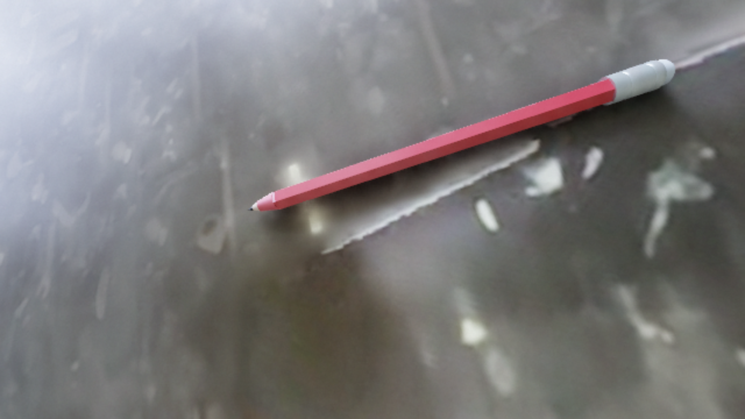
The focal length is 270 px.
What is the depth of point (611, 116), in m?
0.078
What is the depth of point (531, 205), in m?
0.077
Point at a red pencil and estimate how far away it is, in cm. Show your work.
Position in the image: (569, 101)
Endpoints: (248, 210), (675, 68)
Apparent size = sqrt((675 - 248)^2 + (210 - 68)^2) = 450 px
Actual size: about 12.8 cm
Depth = focal length * actual size / apparent size = 270 * 12.8 / 450 = 7.7 cm
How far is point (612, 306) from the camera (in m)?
0.067
